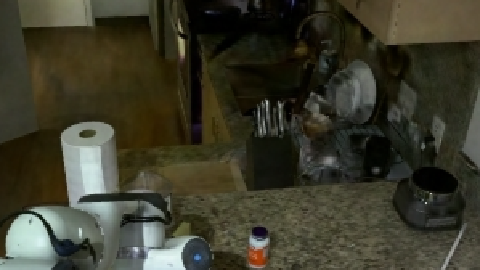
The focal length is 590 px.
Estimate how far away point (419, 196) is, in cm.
163.5
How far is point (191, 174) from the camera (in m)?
2.015
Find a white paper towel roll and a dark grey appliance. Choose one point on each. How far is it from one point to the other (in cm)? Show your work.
White paper towel roll: pixel (87, 143), depth ≈ 145.5 cm
Dark grey appliance: pixel (414, 204), depth ≈ 162.8 cm
Difference in the image plane ≈ 87.7 cm
Depth difference = 162.8 − 145.5 = 17.3 cm
Straight-line distance = √(difference in the image plane² + depth difference²) = √(87.7² + 17.3²) = 89.4 cm
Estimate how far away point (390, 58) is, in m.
2.161
